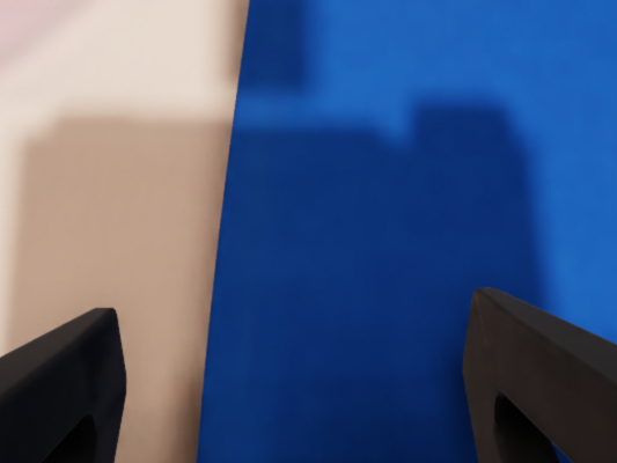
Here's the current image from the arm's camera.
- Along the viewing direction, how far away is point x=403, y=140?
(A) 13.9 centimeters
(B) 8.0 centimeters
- A
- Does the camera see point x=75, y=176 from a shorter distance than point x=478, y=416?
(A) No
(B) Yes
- A
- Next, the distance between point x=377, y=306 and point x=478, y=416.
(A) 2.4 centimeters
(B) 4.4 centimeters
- B
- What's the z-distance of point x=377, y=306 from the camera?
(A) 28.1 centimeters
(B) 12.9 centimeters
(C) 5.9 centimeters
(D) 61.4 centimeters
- B
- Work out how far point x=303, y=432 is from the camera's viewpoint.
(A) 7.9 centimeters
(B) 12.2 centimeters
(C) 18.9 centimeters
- B
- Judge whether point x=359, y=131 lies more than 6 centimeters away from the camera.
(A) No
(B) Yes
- B
